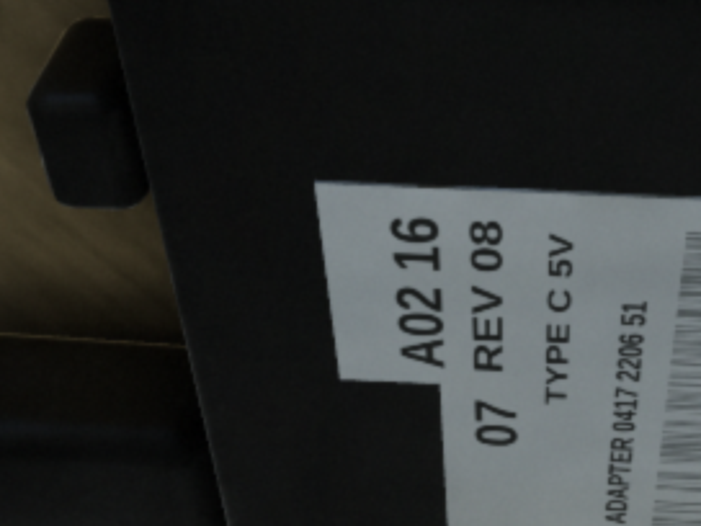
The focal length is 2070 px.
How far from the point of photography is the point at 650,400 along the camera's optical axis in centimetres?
14.0

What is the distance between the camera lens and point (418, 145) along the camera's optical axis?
0.392 feet

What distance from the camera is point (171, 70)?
0.116m

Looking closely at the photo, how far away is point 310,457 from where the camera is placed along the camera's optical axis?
0.496 feet

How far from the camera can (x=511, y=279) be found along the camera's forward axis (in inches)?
5.10

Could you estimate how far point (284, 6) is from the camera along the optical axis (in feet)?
0.364

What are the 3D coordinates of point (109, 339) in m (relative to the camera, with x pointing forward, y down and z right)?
(0.171, 0.006, -0.020)

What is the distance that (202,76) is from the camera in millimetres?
116

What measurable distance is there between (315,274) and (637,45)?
1.19 inches

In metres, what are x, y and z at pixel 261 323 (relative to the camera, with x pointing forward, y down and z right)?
(0.137, 0.004, -0.006)

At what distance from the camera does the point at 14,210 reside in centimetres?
15.7

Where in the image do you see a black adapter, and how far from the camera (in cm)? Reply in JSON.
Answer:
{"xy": [462, 19], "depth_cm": 11.0}
